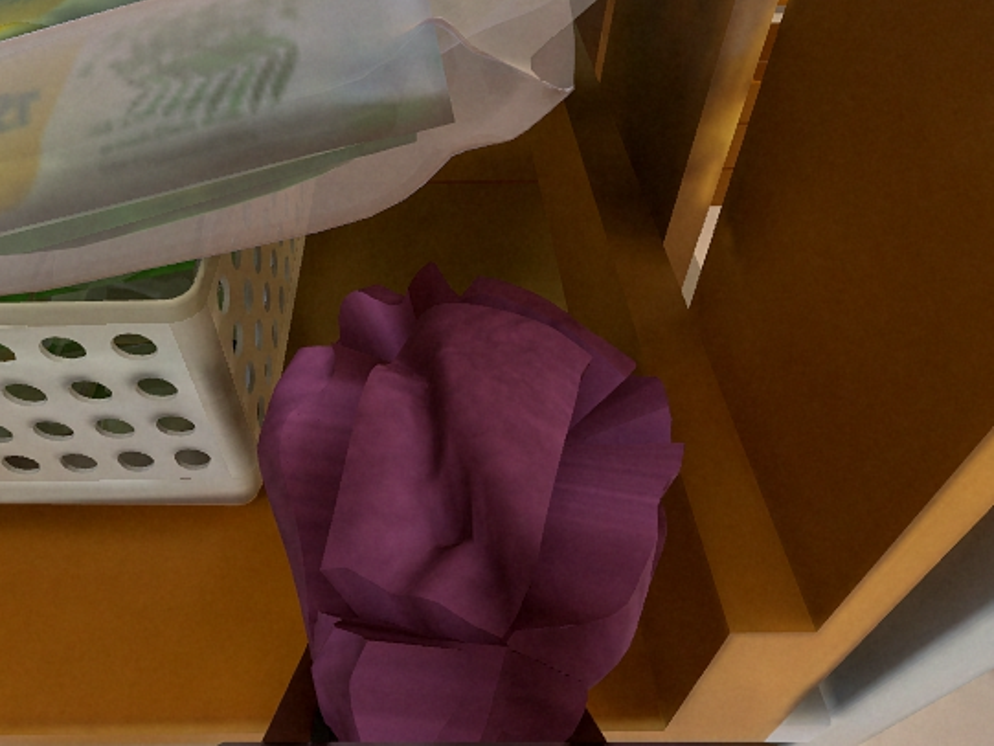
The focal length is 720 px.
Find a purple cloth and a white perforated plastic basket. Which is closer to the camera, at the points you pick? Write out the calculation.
Purple cloth: pixel (530, 429), depth ≈ 12.1 cm
White perforated plastic basket: pixel (203, 384), depth ≈ 17.9 cm
Depths: 12.1 < 17.9
Answer: purple cloth
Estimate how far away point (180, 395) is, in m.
0.18
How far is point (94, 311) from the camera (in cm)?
15.7
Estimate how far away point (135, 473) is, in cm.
21.3
